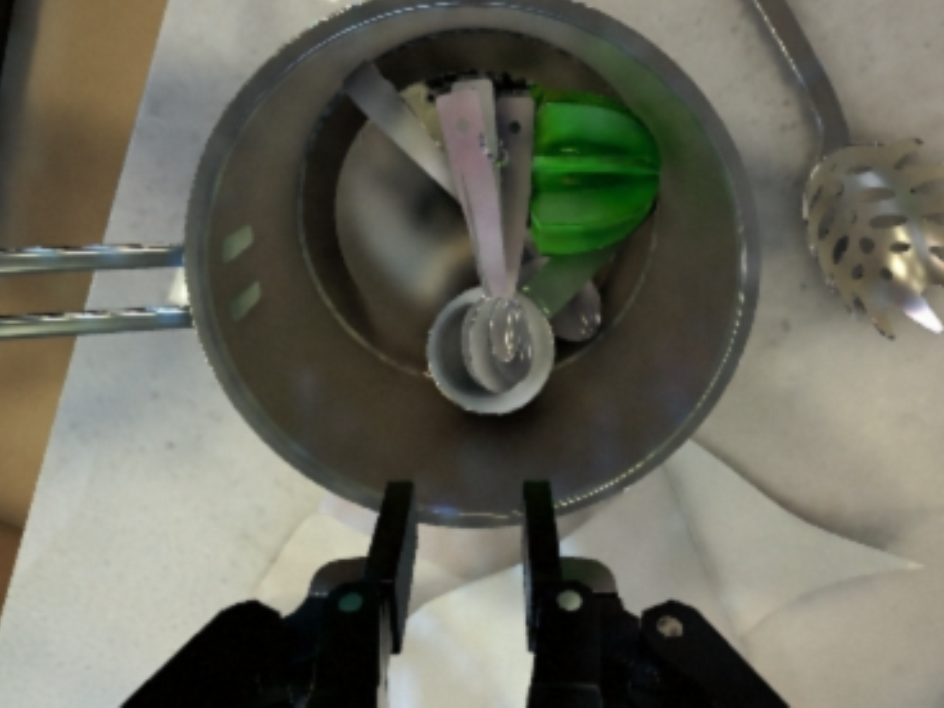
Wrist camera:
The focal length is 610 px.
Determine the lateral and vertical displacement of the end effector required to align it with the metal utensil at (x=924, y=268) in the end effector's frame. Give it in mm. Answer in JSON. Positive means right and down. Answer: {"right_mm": 201, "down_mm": -30}
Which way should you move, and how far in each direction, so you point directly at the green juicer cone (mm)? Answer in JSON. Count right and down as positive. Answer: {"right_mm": 46, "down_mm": -89}
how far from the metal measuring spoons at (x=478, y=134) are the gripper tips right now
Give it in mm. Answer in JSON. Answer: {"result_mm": 136}
